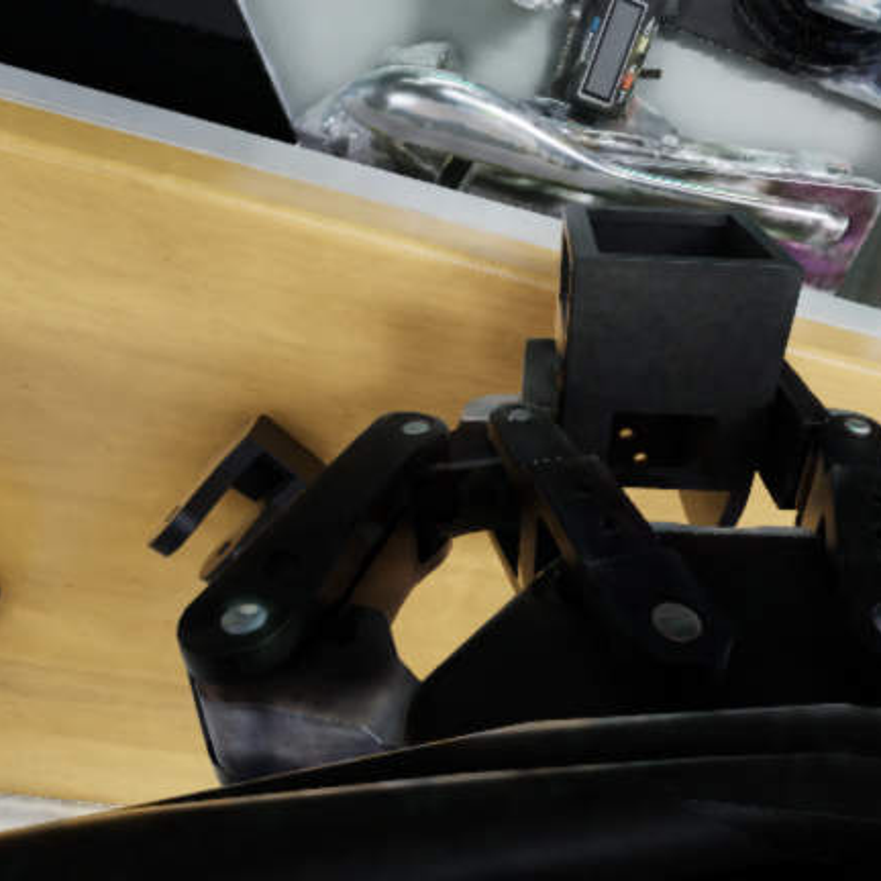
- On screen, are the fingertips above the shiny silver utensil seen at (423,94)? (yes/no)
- No.
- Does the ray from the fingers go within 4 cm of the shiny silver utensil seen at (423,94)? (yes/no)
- No.
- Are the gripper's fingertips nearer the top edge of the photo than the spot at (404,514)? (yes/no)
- Yes.
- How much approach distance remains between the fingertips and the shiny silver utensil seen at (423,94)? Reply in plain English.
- Along where the gripper points, the separation between its tips and the shiny silver utensil seen at (423,94) is 15.4 cm.
